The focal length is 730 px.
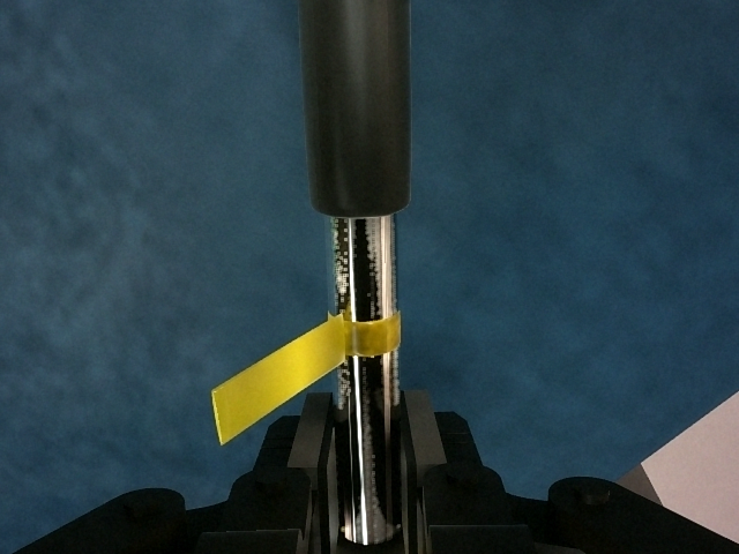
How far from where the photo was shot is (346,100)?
10.8cm

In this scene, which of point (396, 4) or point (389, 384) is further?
point (389, 384)

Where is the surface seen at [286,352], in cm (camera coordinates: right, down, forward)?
(-1.3, 1.2, 11.3)

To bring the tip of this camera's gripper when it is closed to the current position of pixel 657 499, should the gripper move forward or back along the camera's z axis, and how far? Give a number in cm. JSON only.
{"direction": "forward", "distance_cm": 41.6}

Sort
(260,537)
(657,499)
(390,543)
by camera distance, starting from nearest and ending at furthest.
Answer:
(260,537), (390,543), (657,499)

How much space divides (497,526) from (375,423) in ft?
0.14

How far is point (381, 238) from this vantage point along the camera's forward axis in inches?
4.74

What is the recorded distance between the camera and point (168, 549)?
0.10 meters

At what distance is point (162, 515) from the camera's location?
4.07 inches

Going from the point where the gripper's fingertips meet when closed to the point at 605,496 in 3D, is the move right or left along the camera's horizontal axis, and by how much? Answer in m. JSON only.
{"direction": "right", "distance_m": 0.033}

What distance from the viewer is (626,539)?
0.309 ft

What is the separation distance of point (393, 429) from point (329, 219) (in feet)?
0.13

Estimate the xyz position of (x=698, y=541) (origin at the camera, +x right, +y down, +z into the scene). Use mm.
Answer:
(42, 34, 93)

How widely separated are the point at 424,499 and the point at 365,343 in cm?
3.0

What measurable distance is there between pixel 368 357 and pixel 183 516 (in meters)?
0.04

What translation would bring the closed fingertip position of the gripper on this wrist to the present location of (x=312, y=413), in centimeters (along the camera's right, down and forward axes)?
(-1.1, -0.9, -1.0)

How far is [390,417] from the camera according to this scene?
0.432ft

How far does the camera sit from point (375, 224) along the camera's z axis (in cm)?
11.9

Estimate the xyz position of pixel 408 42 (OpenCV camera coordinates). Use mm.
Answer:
(6, -36, 112)

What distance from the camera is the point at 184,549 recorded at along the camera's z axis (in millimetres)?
104

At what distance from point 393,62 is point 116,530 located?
77 millimetres

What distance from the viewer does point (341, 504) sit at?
139 mm

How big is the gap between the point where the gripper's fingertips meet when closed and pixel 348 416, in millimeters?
22

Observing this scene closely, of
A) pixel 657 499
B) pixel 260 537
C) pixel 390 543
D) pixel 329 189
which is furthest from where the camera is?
pixel 657 499

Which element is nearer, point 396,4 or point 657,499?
point 396,4

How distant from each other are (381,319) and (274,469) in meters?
0.03
